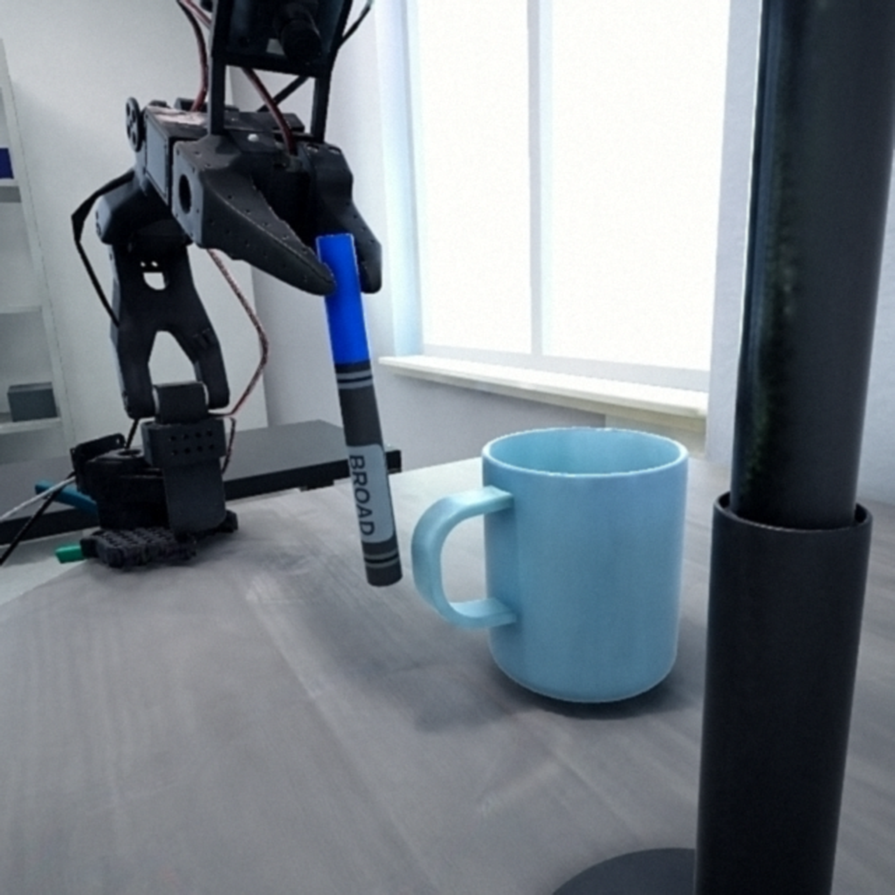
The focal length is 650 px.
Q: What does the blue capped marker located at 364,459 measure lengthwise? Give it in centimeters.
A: 9.0 centimeters
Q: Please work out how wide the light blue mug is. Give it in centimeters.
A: 12.0 centimeters
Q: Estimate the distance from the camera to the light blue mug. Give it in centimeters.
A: 27.4 centimeters
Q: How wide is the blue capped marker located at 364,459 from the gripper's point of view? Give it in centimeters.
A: 1.4 centimeters
